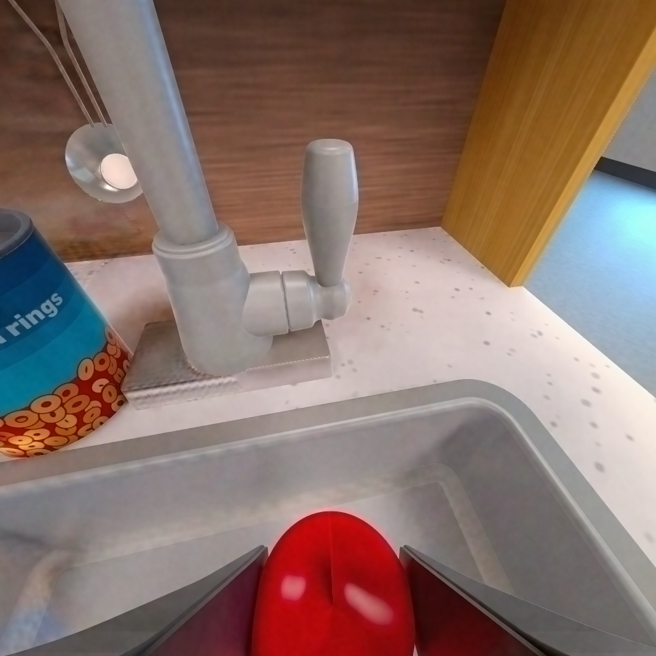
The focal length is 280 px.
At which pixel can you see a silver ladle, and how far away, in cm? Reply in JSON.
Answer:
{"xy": [97, 152], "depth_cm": 16.0}

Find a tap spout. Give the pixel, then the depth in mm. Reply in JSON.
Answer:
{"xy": [123, 54], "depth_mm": 63}

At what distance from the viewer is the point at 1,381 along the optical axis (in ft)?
0.30

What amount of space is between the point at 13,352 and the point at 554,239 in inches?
80.24

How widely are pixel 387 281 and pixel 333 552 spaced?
0.17m

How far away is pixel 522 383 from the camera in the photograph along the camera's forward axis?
14.4 cm

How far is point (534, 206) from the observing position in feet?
0.57

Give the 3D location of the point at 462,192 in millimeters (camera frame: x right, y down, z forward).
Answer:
(116, -116, 237)

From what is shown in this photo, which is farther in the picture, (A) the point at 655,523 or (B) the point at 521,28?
(B) the point at 521,28

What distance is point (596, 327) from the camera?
103.5cm

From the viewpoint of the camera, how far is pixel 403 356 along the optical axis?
15.7 centimetres

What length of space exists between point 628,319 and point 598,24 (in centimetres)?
140.0

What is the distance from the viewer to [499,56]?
0.600 ft

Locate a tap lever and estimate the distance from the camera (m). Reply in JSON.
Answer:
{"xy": [330, 171], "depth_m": 0.089}

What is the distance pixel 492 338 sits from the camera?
0.17 m

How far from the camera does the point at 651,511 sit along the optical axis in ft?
0.34

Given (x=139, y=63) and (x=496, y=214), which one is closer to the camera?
(x=139, y=63)

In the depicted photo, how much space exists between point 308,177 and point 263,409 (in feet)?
0.33

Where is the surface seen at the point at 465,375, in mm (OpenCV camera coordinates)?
(74, 25, 147)

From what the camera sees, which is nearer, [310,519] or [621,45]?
[310,519]
